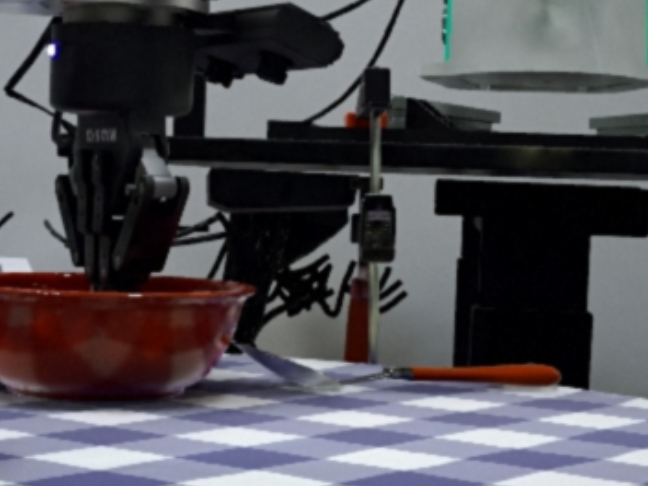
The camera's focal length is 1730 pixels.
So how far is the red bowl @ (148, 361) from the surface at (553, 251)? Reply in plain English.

The estimated distance from the surface at (553, 251) to the red bowl @ (148, 361) is 41.3 centimetres.

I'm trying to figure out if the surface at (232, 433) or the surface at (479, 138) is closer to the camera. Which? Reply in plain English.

Depth-wise, of the surface at (232, 433) and the surface at (479, 138), the nearer is the surface at (232, 433).

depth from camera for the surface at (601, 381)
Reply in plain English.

Judging by eye, the surface at (601, 381) is 232.9 centimetres from the camera.

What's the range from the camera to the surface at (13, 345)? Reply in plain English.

The image puts the surface at (13, 345) at a depth of 83.7 centimetres.

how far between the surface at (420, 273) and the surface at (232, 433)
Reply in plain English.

Measured in 3D, the distance from the surface at (420, 273) to the surface at (232, 433) is 152.1 centimetres.

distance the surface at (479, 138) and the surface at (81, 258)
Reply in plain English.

Measured point to point, the surface at (479, 138) and the surface at (81, 258) are 32.1 centimetres apart.

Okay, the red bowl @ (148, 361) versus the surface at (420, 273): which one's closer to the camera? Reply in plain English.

Of the red bowl @ (148, 361) and the surface at (420, 273), the one in front from the camera's view is the red bowl @ (148, 361).

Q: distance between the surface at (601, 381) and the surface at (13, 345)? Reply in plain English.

A straight line from the surface at (601, 381) to the surface at (13, 345) would be 158.8 centimetres long.

